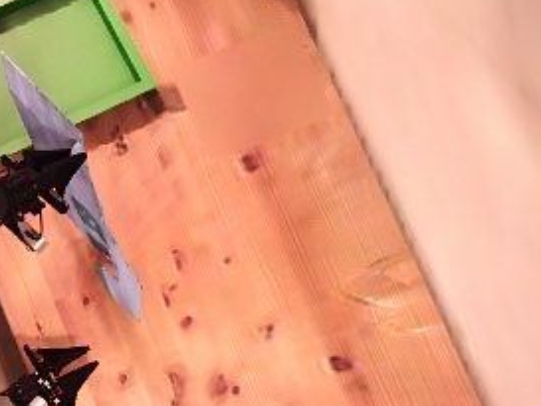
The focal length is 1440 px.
the spot at (108, 28) z distance from camera: 277 cm
distance between the spot at (108, 28) and the spot at (236, 62): 26 cm
the spot at (470, 228) / the spot at (498, 383) distance: 33 cm
camera range to the spot at (470, 228): 245 cm
the spot at (64, 262) camera depth: 266 cm
